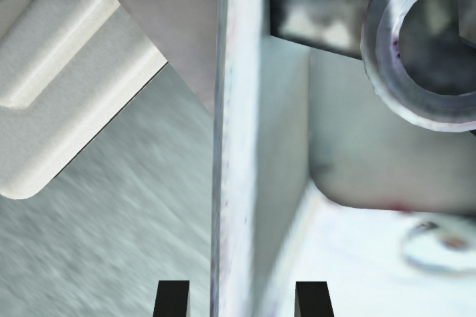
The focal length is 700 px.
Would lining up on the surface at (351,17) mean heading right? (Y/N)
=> Y
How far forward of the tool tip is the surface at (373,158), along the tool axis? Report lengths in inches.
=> 3.2in
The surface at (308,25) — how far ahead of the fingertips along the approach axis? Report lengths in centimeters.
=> 0.9cm
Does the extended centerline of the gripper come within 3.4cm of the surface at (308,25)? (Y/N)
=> N
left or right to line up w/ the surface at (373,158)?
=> right
